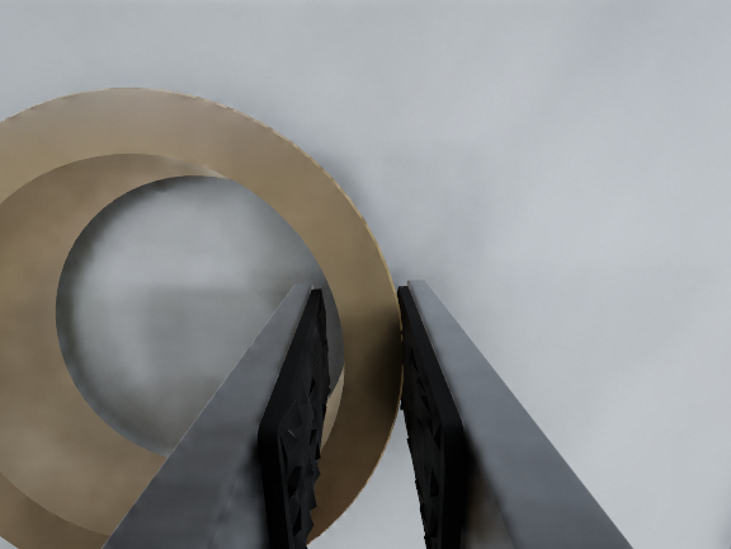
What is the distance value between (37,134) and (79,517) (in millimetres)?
75

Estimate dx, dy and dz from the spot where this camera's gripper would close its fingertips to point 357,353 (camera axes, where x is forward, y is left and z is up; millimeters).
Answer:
(-13, 1, -1)

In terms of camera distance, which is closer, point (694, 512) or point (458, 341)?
point (458, 341)

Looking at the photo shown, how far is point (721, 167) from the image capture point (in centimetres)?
9.9

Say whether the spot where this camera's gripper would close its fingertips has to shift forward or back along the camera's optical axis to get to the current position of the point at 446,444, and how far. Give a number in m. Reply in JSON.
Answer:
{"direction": "back", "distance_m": 0.045}

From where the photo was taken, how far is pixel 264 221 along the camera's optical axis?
0.328ft

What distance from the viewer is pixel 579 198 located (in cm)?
10.0

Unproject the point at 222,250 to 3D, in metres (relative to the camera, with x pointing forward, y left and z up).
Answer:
(0.101, 0.040, 0.007)

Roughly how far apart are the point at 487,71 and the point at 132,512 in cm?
11.1

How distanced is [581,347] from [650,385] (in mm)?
24

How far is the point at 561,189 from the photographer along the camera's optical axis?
0.100 meters

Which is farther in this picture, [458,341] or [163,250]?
[163,250]

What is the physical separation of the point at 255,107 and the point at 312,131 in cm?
1.6

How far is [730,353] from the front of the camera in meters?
0.106

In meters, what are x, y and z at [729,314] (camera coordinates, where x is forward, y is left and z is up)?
(0.105, -0.104, -0.011)

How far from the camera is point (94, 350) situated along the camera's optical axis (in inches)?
4.11

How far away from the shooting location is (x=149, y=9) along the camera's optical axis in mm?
93

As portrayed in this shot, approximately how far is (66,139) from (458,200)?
87 mm

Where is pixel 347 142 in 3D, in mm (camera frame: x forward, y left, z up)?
(98, 5, 36)

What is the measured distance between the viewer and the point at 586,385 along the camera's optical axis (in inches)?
4.22

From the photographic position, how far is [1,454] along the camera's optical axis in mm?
71

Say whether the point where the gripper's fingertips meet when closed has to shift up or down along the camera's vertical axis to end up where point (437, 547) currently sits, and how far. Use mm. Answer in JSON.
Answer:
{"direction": "down", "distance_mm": 17}

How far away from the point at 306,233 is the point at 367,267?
1.3 cm

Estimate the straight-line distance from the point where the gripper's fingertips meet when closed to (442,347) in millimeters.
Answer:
34

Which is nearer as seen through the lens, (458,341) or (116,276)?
(458,341)
